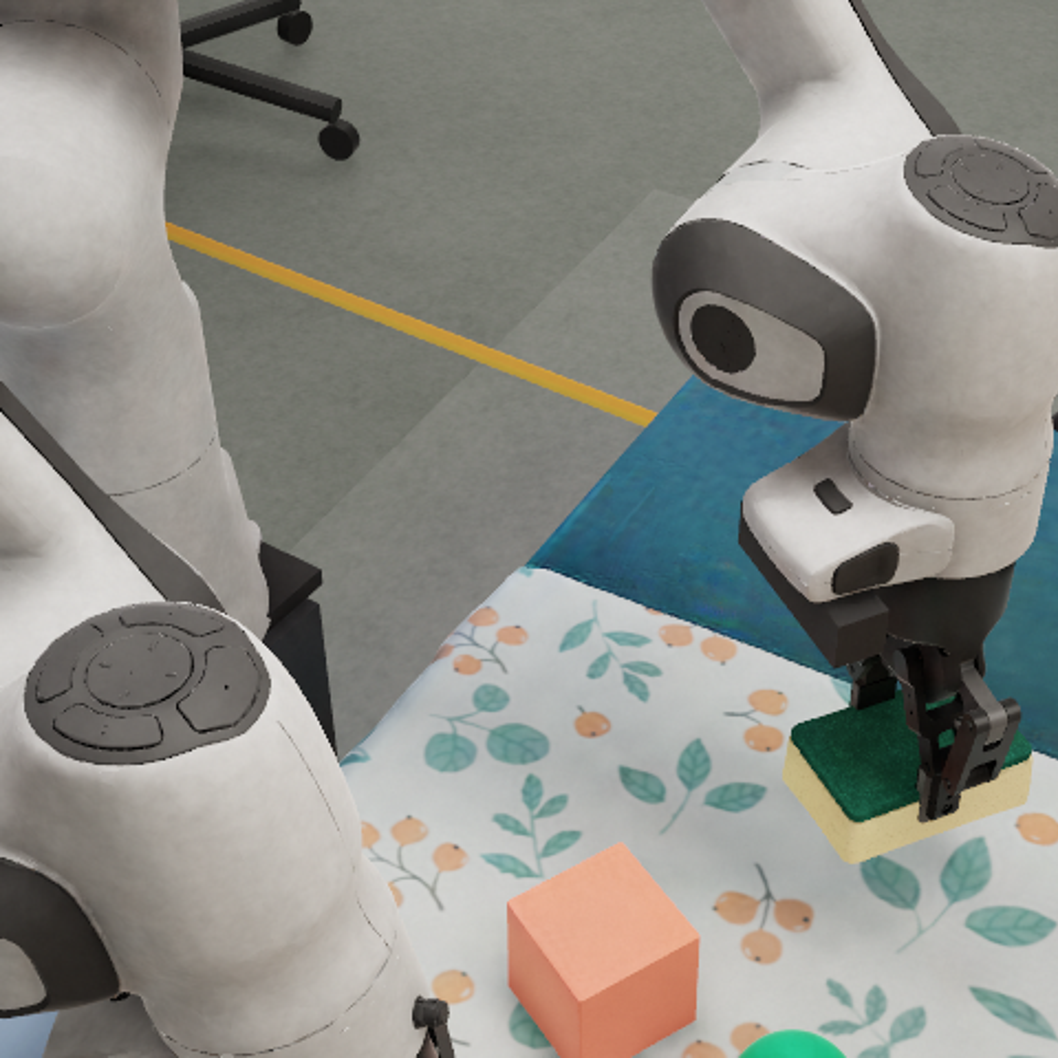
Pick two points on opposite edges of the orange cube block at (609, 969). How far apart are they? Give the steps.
Actual span ≈ 9.6 cm
Opposite edges: (556, 875), (651, 1044)
Span in pixels = √((651 − 556)² + (1044 − 875)²) = 194 px
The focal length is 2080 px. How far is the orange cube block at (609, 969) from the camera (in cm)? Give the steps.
Distance = focal length × actual span / span in pixels = 2080 × 9.6 / 194 = 102.9 cm
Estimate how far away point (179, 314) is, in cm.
106.3
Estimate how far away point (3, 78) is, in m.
0.943
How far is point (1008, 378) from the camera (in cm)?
83.6
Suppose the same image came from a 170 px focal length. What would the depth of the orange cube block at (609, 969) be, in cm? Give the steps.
Distance = focal length × actual span / span in pixels = 170 × 9.6 / 194 = 8.4 cm
